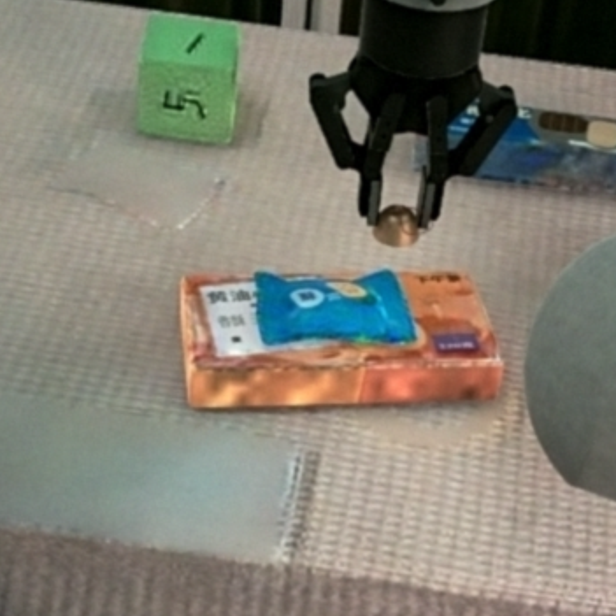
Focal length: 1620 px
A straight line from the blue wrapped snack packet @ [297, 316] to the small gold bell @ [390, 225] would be 3.4 inches long.
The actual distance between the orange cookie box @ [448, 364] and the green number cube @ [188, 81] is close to 13.5 inches.
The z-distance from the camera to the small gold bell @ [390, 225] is 41.6 inches.
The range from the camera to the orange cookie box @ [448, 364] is 41.7 inches.
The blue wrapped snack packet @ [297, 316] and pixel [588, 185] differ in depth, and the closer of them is the blue wrapped snack packet @ [297, 316].
